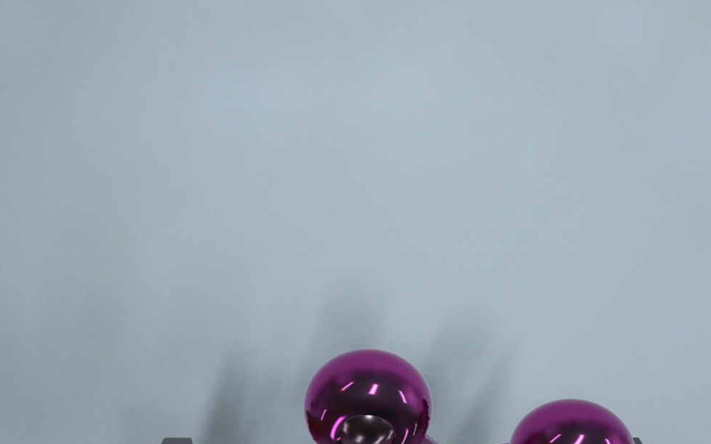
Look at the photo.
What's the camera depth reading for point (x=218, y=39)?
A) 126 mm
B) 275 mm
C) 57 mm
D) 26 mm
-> A
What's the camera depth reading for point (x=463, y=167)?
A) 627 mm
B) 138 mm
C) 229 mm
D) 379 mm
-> B
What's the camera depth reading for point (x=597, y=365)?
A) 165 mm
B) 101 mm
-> A
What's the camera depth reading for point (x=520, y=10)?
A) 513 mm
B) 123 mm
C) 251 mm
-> B
